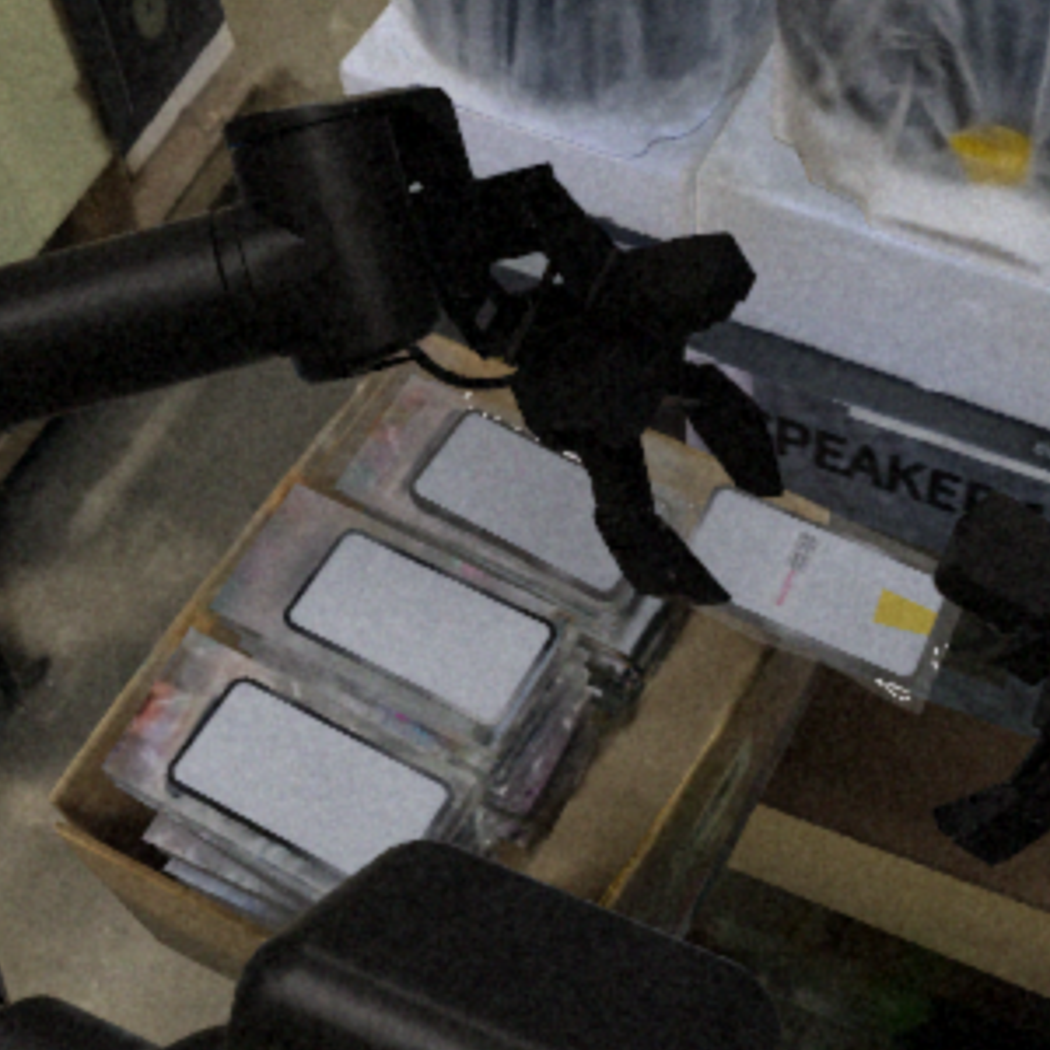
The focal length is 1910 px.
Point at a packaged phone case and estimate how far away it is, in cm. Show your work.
Location: (323, 757)
Opposite edges: (248, 850), (327, 700)
Apparent size = √((327 - 248)² + (850 - 700)²) = 170 px
Actual size ≈ 9.9 cm
Depth = focal length × actual size / apparent size = 1910 × 9.9 / 170 = 111.2 cm
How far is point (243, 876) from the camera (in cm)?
116.8
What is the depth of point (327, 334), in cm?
89.1
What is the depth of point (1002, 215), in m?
0.991
